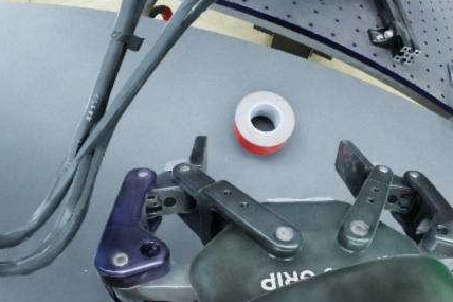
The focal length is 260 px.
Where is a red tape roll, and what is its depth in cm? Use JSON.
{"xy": [281, 118], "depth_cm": 21.6}
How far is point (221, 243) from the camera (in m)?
0.076
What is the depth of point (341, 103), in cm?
25.3
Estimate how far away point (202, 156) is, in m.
0.129
